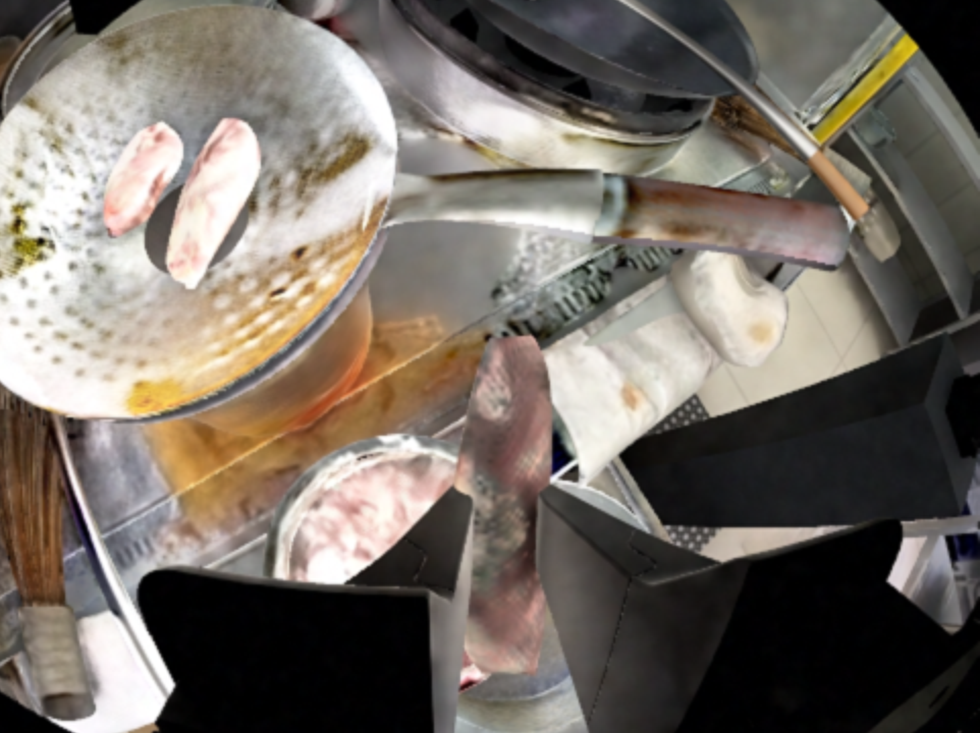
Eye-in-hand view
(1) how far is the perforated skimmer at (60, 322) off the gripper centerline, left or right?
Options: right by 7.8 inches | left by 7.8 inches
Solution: left by 7.8 inches
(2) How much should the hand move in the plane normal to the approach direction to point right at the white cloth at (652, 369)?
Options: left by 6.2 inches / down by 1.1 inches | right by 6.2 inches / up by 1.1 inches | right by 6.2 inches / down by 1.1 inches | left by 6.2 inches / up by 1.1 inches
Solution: right by 6.2 inches / down by 1.1 inches
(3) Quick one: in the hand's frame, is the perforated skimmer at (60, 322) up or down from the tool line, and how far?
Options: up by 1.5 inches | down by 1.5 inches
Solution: up by 1.5 inches
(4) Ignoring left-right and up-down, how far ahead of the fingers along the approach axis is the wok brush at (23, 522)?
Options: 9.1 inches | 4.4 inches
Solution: 4.4 inches
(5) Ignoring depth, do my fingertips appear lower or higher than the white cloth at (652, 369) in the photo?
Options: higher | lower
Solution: lower
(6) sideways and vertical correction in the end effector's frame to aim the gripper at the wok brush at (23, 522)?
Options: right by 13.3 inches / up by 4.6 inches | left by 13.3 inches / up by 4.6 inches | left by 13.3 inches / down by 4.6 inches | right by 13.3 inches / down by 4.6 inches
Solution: left by 13.3 inches / down by 4.6 inches
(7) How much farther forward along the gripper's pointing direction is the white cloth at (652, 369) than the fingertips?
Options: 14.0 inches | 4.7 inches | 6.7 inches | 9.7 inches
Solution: 9.7 inches
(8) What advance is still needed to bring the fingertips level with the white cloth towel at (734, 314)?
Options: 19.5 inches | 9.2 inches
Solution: 9.2 inches
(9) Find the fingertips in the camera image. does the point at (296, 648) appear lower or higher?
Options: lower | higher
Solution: lower
